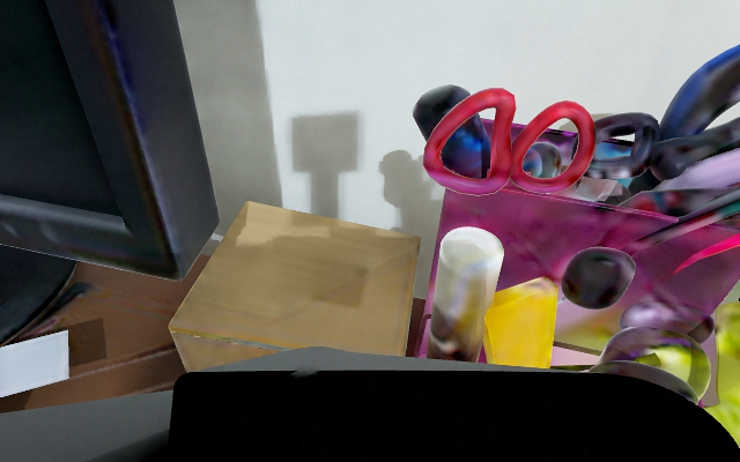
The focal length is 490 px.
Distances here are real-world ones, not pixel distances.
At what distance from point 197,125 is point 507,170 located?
0.096m

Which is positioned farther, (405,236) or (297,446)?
(405,236)

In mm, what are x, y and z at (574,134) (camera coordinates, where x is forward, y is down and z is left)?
(191, -37, -79)

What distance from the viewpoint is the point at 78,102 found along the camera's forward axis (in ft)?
0.407

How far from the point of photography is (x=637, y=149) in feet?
0.574

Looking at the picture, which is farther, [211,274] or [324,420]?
[211,274]

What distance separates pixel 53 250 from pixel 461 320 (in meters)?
0.133

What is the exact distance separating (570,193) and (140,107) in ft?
0.495

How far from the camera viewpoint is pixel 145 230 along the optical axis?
0.140 meters

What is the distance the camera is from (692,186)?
157 millimetres

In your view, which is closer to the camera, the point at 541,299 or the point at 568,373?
the point at 568,373

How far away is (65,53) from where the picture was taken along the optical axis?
0.112 m

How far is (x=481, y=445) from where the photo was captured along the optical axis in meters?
0.026

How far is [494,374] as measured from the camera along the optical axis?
0.078ft

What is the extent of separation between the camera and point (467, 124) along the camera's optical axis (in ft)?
0.521

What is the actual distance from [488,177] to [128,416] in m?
0.148

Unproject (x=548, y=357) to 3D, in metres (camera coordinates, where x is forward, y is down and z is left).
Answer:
(0.170, 0.044, -0.062)
